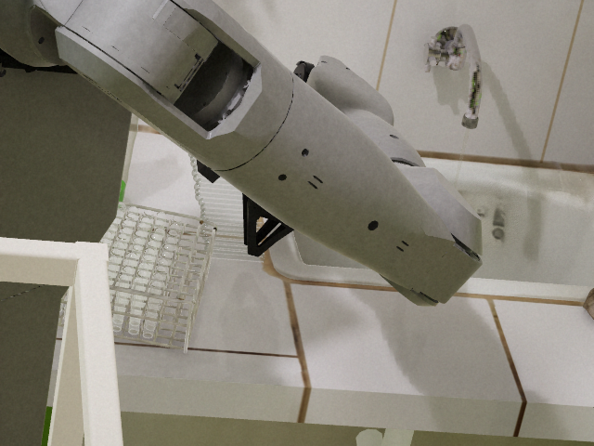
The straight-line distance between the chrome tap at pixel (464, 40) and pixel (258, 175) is 2.9ft.
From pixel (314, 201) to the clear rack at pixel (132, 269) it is 1.8ft.
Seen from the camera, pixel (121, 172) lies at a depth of 7.3ft.
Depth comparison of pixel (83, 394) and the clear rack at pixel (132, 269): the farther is the clear rack at pixel (132, 269).
